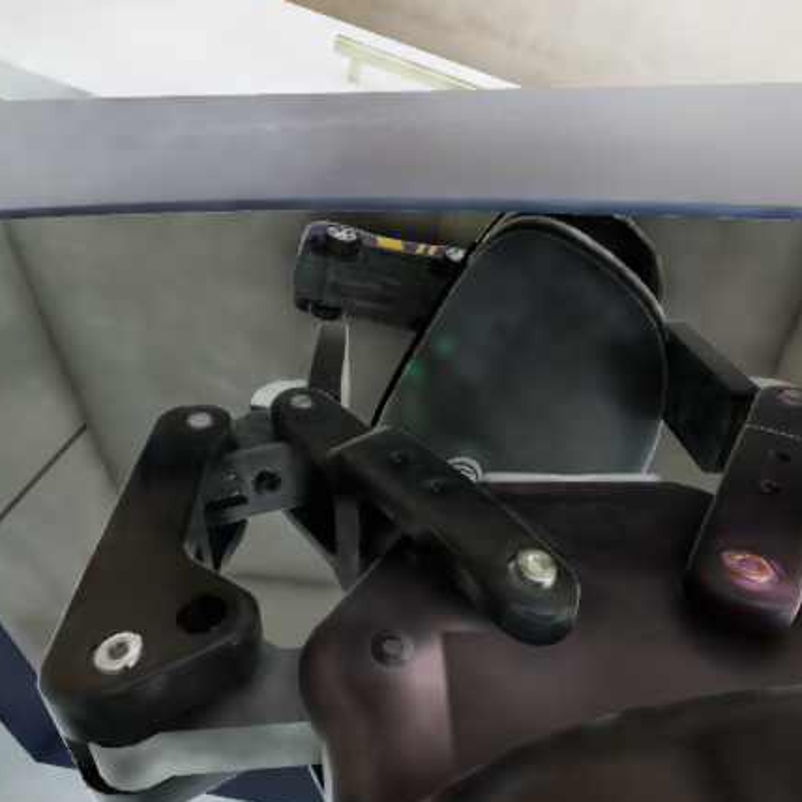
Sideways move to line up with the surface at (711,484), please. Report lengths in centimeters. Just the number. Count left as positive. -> -11.3
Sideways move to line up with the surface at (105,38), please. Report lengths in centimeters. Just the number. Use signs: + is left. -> +16.1
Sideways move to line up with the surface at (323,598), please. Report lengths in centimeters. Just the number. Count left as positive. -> +6.2
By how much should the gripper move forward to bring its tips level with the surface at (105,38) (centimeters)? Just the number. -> 16.9
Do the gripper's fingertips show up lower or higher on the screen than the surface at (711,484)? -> Higher
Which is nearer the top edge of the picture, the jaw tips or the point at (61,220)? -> The point at (61,220)
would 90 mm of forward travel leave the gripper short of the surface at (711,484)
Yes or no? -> No
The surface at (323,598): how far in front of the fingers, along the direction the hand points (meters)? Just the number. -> 0.081
